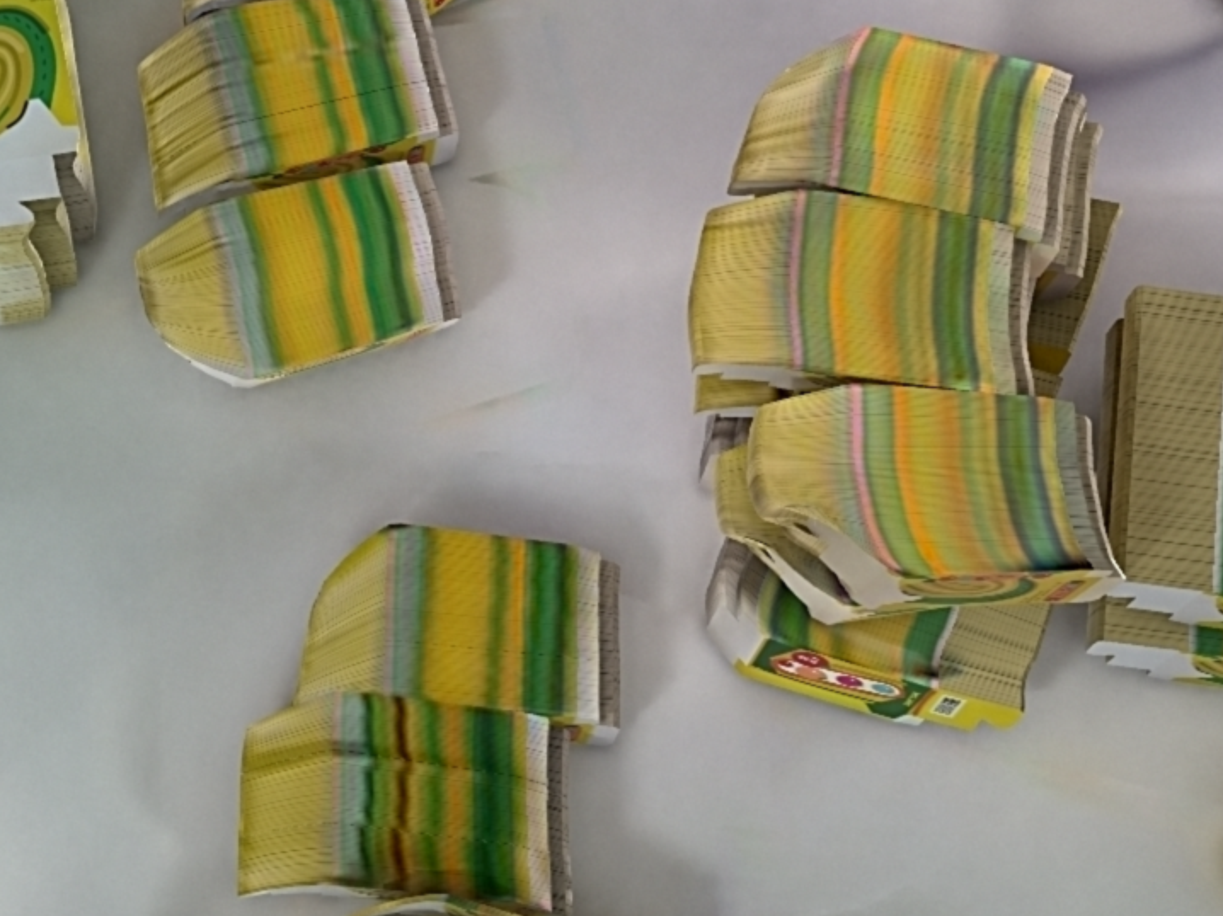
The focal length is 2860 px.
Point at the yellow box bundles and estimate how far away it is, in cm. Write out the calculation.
Pixel: (278, 862)
Edge pixels: (238, 855), (570, 884)
Size in the image = sqrt((570 - 238)^2 + (884 - 855)^2) = 333 px
Real size: about 18.4 cm
Depth = focal length * real size / size in the image = 2860 * 18.4 / 333 = 158.0 cm
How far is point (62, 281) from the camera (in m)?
1.71
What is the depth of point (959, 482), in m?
1.51
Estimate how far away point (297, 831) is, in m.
1.57
